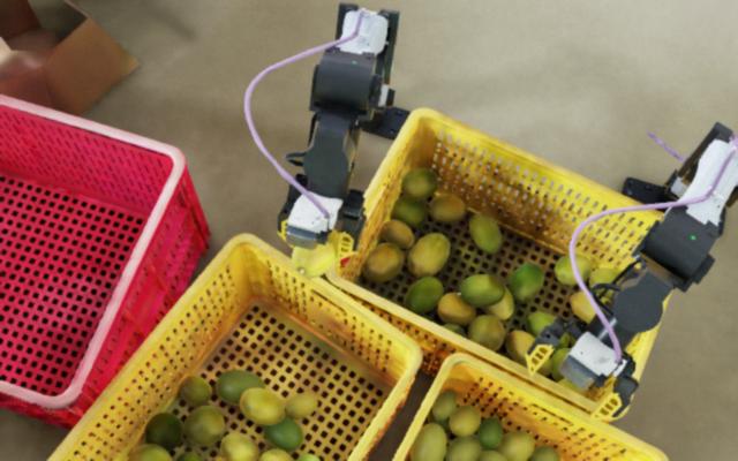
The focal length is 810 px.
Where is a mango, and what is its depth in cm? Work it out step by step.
Position in the image: (426, 182)
Edge pixels: (400, 184), (439, 184)
Span in the image = 439 - 400 = 39 px
True span ≈ 7.2 cm
Distance from the camera = focal length * true span / span in the image = 810 * 7.2 / 39 = 149.5 cm
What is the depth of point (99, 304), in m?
1.47
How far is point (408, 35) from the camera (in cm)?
173.5
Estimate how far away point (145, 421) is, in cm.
134.9
